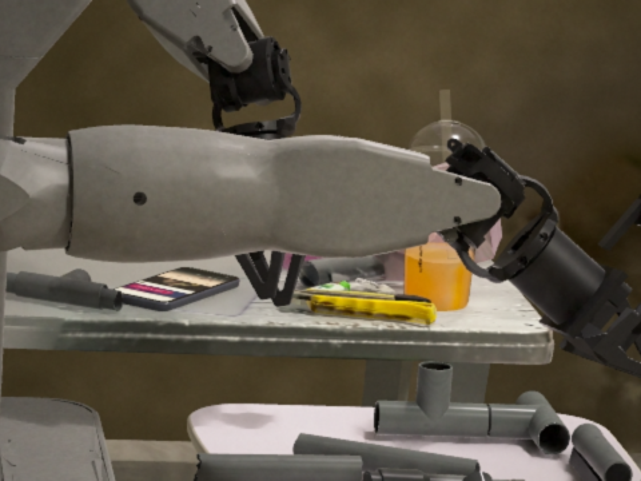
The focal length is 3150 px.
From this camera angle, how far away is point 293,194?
240.0 centimetres

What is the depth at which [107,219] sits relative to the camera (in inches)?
93.35

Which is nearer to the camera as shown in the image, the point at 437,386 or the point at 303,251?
the point at 303,251

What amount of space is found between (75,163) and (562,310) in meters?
0.402

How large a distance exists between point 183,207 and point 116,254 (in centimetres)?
6.5

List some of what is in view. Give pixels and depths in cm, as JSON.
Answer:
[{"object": "phone", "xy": [146, 291], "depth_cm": 317.5}, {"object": "yellow utility knife", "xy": [362, 305], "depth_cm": 316.3}, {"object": "grey tee", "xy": [533, 418], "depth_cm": 289.1}, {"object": "grey pipe fitting", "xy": [438, 422], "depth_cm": 288.3}]

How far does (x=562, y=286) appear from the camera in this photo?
2.458m

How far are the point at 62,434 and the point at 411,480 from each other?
37.8cm

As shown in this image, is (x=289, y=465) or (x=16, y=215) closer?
(x=16, y=215)

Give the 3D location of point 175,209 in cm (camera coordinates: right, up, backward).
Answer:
(-10.9, 2.4, -237.7)

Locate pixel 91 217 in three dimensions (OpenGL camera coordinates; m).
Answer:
(-0.172, 0.018, -2.370)

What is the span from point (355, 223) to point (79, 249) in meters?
0.212

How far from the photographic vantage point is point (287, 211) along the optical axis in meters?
2.401

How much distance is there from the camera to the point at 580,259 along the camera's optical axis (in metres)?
2.466

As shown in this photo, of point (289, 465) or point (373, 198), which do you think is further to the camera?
point (289, 465)

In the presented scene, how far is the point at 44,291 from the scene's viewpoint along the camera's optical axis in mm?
3139

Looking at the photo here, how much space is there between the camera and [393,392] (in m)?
3.571

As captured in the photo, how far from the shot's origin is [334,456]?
2729 millimetres
